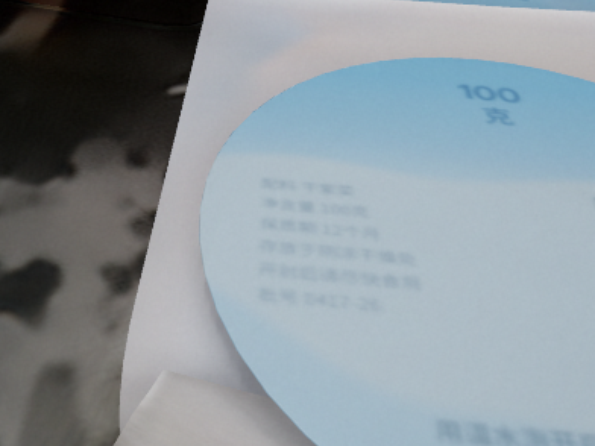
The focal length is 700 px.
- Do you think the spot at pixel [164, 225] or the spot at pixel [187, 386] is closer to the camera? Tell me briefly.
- Closer: the spot at pixel [187, 386]
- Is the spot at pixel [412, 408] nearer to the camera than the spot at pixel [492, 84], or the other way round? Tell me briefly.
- Looks like the spot at pixel [412, 408].
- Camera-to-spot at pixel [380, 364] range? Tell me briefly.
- Estimated at 128 mm.
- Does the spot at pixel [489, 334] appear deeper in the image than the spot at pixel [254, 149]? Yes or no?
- no
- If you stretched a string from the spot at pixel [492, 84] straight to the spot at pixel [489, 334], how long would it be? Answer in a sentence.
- I'd say 92 mm.
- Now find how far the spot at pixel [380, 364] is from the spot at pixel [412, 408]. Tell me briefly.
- 10 mm
